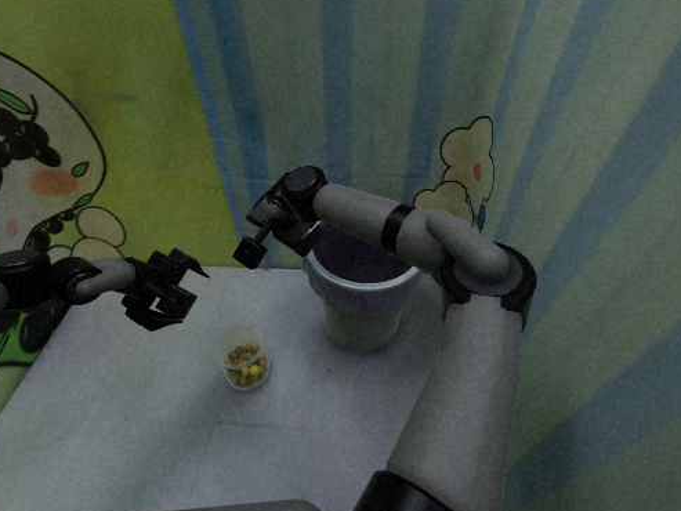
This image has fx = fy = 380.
What's the as-the-crow-flies distance from the clear plastic popcorn jar at (247, 380) to the clear plastic container at (245, 352)? Measure in cm.
Answer: 7.6 cm.
Is the separation between the clear plastic container at (245, 352) and the camera under 130 cm? Yes or no?
Answer: Yes.
Tell me the distance from the camera to the spot at (467, 485). Measure in cm.
Answer: 23.2 cm.
